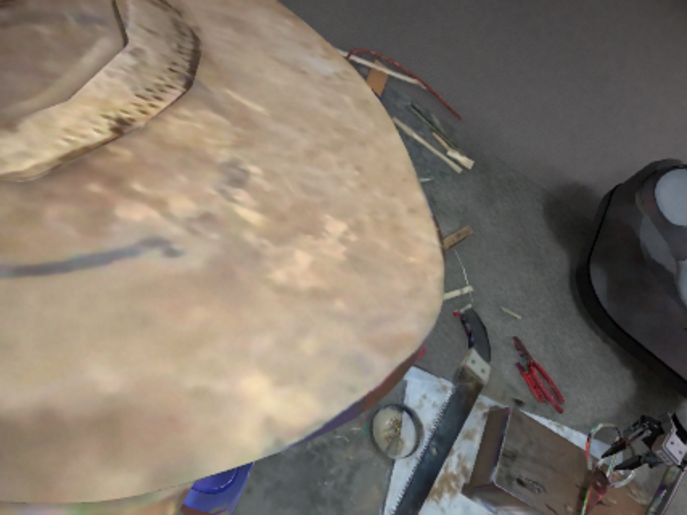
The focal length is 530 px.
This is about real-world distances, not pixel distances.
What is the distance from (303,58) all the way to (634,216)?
107.8 centimetres

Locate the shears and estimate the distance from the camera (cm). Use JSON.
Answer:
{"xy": [597, 486], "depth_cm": 100.1}

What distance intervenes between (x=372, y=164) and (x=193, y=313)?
0.26 m

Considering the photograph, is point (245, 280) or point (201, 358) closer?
point (201, 358)

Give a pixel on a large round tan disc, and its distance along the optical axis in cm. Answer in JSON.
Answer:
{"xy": [206, 269], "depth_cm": 43.9}

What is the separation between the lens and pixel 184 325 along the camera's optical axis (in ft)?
1.34

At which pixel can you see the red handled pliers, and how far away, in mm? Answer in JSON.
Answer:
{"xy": [531, 364], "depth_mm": 1248}

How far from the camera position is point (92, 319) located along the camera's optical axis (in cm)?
38.8

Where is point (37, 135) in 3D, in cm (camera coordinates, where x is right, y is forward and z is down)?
(-24.5, 43.1, -9.8)

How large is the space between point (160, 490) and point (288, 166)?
1.013 ft

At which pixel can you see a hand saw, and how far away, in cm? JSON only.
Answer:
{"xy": [470, 364], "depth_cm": 117.8}

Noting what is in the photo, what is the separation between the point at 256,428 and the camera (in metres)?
0.39

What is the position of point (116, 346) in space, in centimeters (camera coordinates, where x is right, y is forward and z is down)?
(-16.3, 38.4, 6.4)

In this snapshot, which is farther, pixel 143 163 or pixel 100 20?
pixel 100 20

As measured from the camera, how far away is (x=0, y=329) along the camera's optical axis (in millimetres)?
363

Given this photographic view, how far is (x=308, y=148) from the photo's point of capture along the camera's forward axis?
0.55 m

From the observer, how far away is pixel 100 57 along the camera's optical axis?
50.3 cm

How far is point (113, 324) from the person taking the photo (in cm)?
39.1

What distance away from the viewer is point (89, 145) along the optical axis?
0.45 meters

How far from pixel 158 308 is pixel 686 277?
87.3 cm
